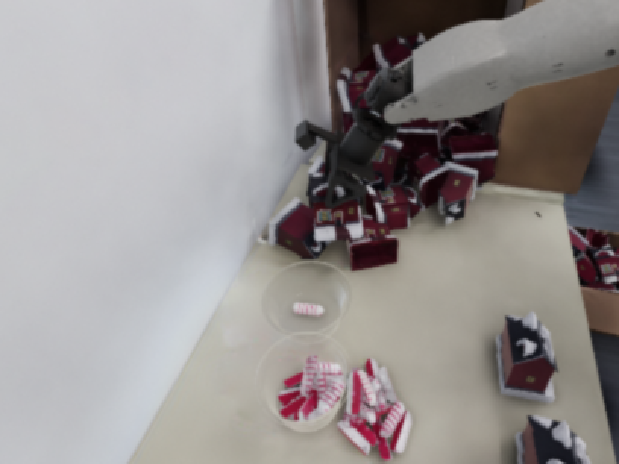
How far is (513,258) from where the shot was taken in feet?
2.504

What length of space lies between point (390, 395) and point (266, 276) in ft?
1.021

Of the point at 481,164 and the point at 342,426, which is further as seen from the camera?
the point at 481,164

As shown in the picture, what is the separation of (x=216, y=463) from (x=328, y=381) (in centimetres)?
17.4

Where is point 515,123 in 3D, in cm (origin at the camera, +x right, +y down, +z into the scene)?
(41.9, -22.0, 78.3)

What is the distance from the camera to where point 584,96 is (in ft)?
2.298

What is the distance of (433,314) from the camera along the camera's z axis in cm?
70.1

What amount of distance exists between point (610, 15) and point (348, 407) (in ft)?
1.858

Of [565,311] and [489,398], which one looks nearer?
[489,398]

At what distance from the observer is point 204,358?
2.291 feet

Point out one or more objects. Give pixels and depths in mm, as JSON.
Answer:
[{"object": "clear plastic bowl", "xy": [298, 343], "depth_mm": 631}, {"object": "dark red house", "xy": [363, 257], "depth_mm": 801}]

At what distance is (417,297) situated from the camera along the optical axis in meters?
0.728

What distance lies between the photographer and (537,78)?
47.4cm

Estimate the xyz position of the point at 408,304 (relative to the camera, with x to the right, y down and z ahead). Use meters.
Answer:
(0.178, 0.120, 0.722)

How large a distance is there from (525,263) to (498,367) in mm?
229

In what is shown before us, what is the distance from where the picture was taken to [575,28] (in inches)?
16.53

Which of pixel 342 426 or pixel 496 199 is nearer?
pixel 342 426

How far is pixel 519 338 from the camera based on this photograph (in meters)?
0.554
